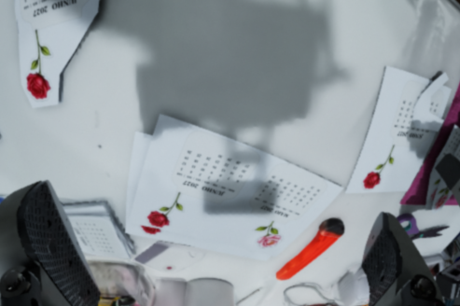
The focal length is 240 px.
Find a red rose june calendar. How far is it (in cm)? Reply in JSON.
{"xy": [395, 125], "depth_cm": 18.8}
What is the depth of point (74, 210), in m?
0.252
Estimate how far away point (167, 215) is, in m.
0.263
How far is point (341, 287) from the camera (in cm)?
37.9
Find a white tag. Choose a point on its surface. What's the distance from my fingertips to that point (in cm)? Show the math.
Where the fingertips would meet: pixel (225, 206), depth ≈ 9.8 cm
White tag: pixel (177, 257), depth ≈ 33.1 cm
Ahead = object depth - fingertip depth = 33.1 - 9.8 = 23.3 cm
Right of the fingertips ≈ -5.9 cm
Down from the fingertips ≈ 10.6 cm
Straight-line distance = √(ahead² + right² + down²) = √(23.3² + (-5.9)² + 10.6²) = 26.3 cm
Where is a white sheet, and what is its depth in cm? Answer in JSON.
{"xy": [196, 187], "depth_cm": 23.9}
